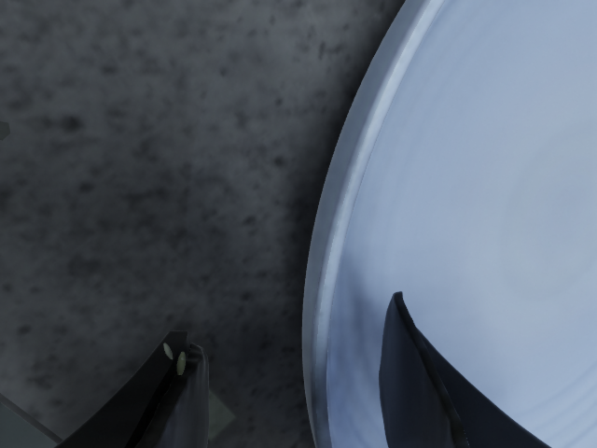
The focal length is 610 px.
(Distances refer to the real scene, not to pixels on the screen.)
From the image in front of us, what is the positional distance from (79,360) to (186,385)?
0.121ft

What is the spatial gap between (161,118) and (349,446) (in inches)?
3.70

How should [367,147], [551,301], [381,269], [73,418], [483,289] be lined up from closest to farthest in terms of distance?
1. [367,147]
2. [73,418]
3. [381,269]
4. [483,289]
5. [551,301]

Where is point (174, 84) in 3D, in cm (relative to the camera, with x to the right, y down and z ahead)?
(-2.4, -2.7, 11.6)

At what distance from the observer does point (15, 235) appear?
0.110 meters

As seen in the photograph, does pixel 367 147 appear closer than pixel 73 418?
Yes

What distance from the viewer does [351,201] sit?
10.4cm

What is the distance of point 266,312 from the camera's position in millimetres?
145

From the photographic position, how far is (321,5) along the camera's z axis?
0.126 m

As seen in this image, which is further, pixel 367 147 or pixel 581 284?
pixel 581 284

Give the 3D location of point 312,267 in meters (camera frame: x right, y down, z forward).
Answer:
(0.003, 0.008, 0.113)

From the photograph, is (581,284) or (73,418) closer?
(73,418)

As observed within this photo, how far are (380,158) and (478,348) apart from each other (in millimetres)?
82

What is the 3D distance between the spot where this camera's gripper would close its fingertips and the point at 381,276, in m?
0.040

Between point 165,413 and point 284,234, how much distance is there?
0.196ft

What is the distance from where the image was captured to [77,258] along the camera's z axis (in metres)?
0.117

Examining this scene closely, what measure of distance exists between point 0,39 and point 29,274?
0.138 feet

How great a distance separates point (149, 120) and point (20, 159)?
0.024 metres

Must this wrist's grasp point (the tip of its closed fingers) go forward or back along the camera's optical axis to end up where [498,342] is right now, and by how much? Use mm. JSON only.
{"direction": "forward", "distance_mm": 68}

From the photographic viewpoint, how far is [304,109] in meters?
0.132

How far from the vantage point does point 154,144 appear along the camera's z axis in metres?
0.117

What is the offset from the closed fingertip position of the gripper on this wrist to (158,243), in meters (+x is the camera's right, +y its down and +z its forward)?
(-0.028, -0.025, 0.001)

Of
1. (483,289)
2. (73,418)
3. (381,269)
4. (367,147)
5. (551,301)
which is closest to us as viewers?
(367,147)

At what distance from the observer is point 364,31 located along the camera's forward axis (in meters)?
0.134

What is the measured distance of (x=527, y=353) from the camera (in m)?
0.203

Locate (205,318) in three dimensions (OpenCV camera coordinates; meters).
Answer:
(-0.021, 0.021, 0.137)

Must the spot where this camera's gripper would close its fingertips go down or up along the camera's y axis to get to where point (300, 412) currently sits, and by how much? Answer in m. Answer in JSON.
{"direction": "down", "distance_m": 0.021}
